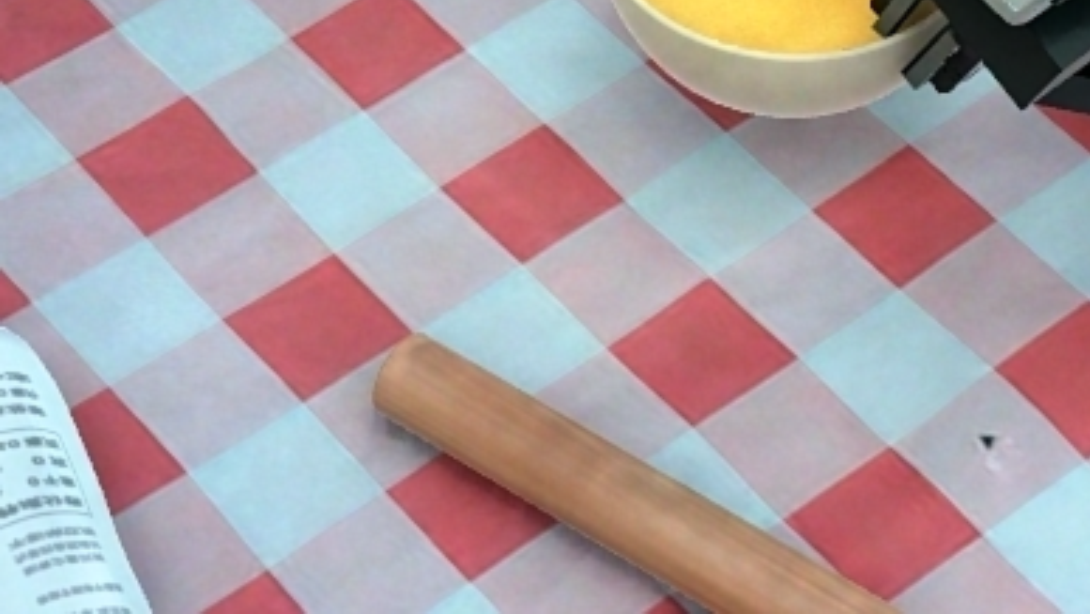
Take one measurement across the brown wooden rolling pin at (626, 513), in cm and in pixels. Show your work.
True span ~ 2.6 cm
Edges: (607, 548), (654, 467)
Span in the image = sqrt((654 - 607)**2 + (548 - 467)**2) = 94 px
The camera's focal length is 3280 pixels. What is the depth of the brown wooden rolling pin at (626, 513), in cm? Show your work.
Distance = focal length * true span / span in the image = 3280 * 2.6 / 94 = 90.7 cm
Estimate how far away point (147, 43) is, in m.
1.043
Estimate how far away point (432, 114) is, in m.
1.023
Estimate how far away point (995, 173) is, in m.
1.005
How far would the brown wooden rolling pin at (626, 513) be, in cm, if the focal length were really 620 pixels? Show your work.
Distance = focal length * true span / span in the image = 620 * 2.6 / 94 = 17.1 cm
